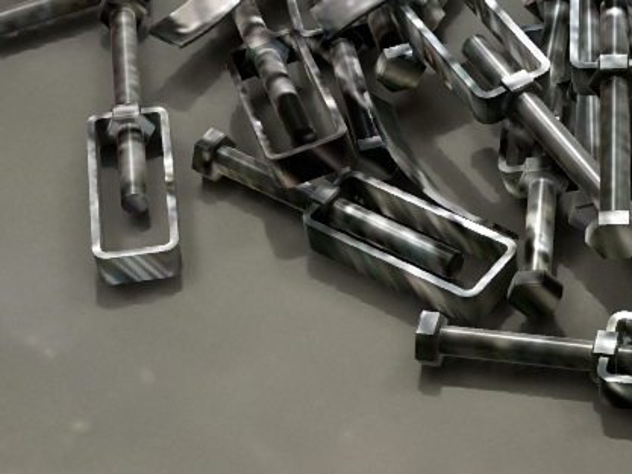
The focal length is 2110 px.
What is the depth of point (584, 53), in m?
0.743
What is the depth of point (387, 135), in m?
0.735
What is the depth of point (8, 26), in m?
0.804
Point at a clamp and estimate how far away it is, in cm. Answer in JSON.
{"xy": [375, 194], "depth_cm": 72.6}
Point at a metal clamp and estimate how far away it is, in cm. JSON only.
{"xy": [149, 123], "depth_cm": 76.0}
